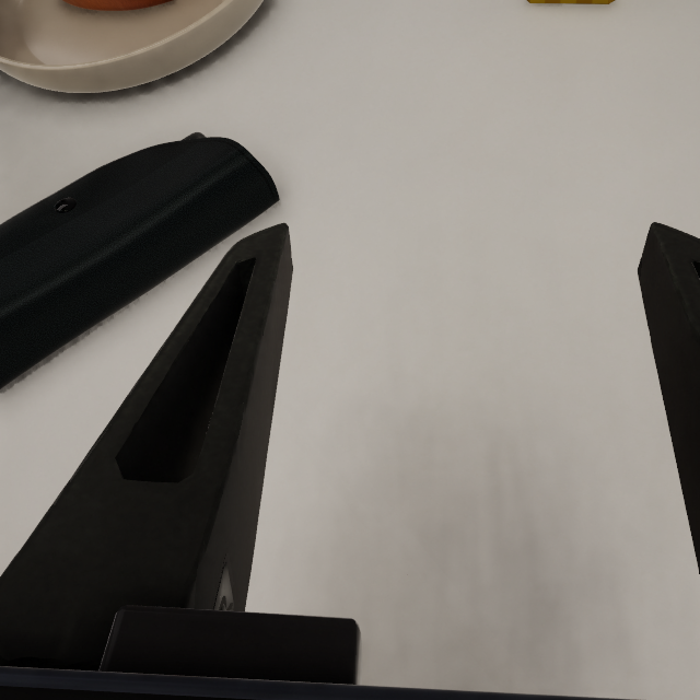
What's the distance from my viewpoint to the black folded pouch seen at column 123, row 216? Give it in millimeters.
373 millimeters
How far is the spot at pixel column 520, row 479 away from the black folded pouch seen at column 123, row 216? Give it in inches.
8.4 inches
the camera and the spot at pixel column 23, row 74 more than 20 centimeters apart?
Yes
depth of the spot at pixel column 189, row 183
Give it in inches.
14.7 inches
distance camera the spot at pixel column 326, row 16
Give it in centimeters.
47.4 centimeters
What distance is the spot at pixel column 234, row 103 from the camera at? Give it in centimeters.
45.1 centimeters
